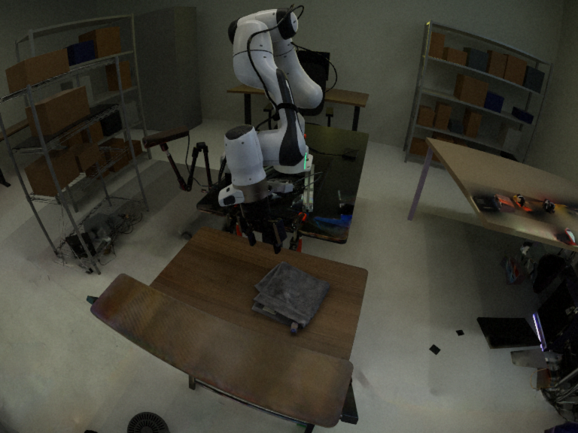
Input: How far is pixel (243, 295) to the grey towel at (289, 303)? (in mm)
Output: 141 millimetres.
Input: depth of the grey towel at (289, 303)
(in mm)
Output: 740 millimetres.
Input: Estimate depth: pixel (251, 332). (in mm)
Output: 555 millimetres.
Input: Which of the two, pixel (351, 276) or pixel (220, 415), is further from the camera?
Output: Pixel (220, 415).
